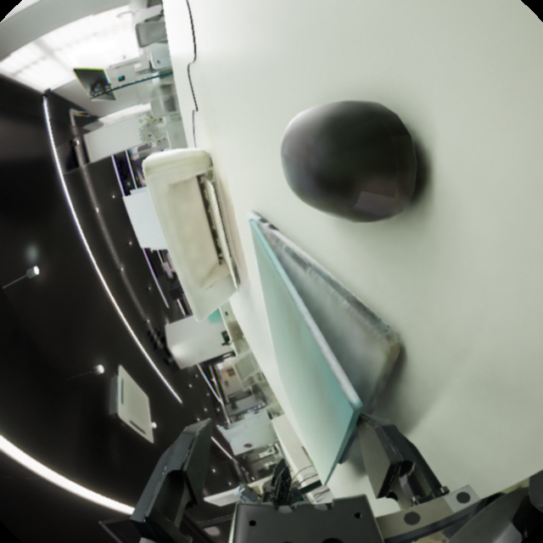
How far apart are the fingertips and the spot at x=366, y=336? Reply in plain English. The distance from the fingertips to the spot at x=366, y=336 is 7.3 cm.
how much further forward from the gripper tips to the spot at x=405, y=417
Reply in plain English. In the gripper's forward direction, the gap from the tips to the spot at x=405, y=417 measures 2.6 cm.
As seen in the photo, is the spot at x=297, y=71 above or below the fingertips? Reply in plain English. In the photo, the spot at x=297, y=71 is above the fingertips.
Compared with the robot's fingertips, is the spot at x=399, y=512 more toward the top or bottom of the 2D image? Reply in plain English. The spot at x=399, y=512 is nearer the bottom of the 2D image than the robot's fingertips.
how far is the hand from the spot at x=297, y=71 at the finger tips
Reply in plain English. The spot at x=297, y=71 is located 22.4 cm from the end effector's fingertips.
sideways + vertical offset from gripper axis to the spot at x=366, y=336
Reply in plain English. To center the spot at x=366, y=336 on the tool axis, the gripper moves 5.3 cm right and 4.1 cm up.
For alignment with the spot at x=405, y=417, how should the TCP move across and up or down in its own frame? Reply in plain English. To center the spot at x=405, y=417 on the tool axis, the gripper moves 9.3 cm right and 2.8 cm down.
